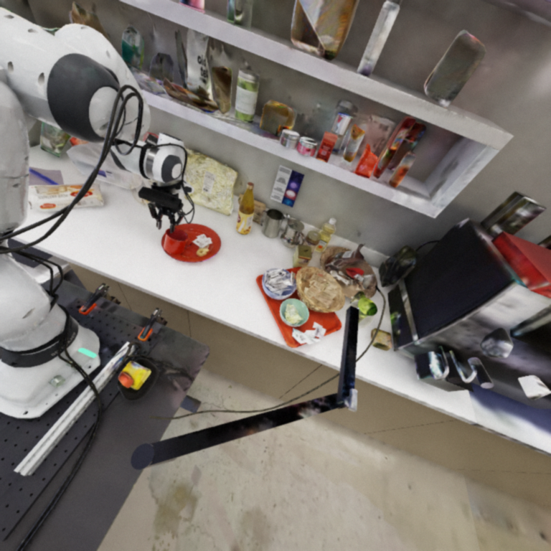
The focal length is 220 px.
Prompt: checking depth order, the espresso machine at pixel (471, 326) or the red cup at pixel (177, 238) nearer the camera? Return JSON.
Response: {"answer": "espresso machine"}

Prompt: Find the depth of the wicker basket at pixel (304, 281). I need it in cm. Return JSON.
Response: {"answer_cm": 102.0}

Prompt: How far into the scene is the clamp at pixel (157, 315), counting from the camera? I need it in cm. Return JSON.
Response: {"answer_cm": 73.0}

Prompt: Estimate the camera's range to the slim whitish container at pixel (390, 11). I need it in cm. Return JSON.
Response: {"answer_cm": 53.2}

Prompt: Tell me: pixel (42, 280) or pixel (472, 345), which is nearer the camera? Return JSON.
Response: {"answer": "pixel (472, 345)"}

